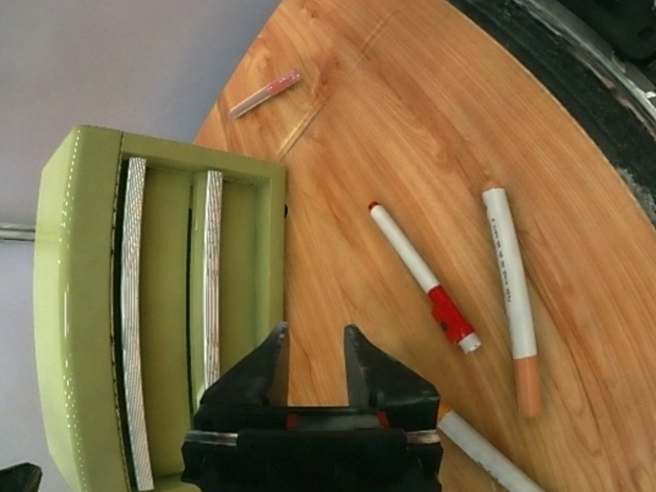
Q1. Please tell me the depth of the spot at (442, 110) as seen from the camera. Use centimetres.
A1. 21.5 cm.

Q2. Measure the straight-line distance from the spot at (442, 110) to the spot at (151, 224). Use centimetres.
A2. 21.5 cm.

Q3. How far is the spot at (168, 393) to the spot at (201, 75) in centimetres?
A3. 44.3 cm.

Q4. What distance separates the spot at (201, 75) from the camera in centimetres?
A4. 49.1 cm.

